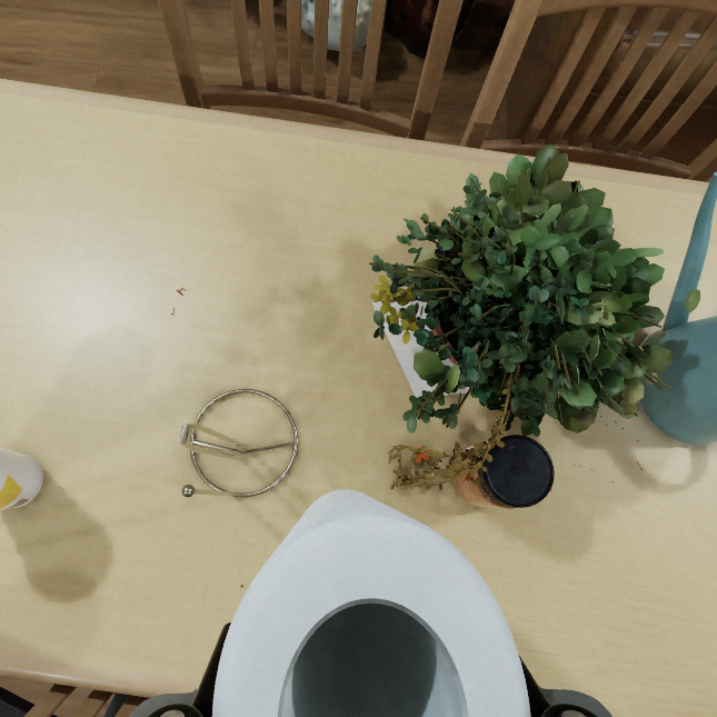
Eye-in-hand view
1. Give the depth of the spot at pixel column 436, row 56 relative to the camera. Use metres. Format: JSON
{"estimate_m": 0.876}
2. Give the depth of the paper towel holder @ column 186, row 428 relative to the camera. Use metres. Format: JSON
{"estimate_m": 0.376}
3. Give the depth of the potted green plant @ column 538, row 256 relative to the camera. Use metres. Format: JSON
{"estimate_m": 0.521}
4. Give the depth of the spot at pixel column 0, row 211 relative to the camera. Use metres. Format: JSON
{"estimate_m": 0.698}
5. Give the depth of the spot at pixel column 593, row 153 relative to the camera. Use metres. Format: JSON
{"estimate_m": 1.057}
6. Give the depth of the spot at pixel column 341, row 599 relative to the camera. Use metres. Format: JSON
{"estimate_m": 0.103}
